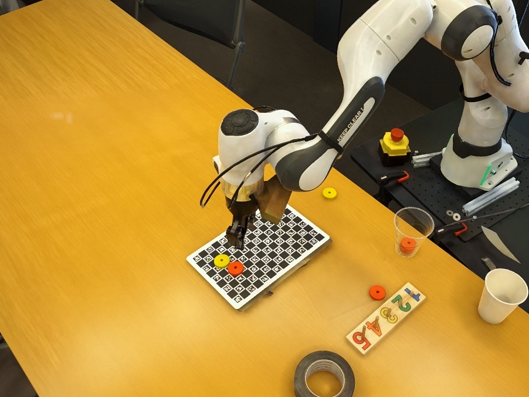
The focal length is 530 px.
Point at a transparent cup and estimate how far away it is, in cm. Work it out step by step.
Location: (414, 224)
Opposite edges: (395, 246), (423, 210)
Size in the image = sqrt((423 - 395)**2 + (246 - 210)**2) = 46 px
Physical size ~ 11.3 cm
Depth = focal length * physical size / size in the image = 530 * 11.3 / 46 = 130.2 cm
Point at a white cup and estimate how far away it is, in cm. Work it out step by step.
Location: (499, 293)
Opposite edges: (479, 314), (518, 274)
Size in the image = sqrt((518 - 479)**2 + (314 - 274)**2) = 56 px
Physical size ~ 12.6 cm
Depth = focal length * physical size / size in the image = 530 * 12.6 / 56 = 119.2 cm
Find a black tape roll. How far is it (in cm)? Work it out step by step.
Location: (311, 364)
Opposite edges: (294, 376), (354, 376)
Size in the image = 354 - 294 = 60 px
Physical size ~ 11.9 cm
Depth = focal length * physical size / size in the image = 530 * 11.9 / 60 = 105.1 cm
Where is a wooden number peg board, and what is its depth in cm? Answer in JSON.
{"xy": [377, 329], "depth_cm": 116.2}
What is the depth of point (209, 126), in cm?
162.6
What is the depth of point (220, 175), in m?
0.93
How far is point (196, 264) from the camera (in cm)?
127.4
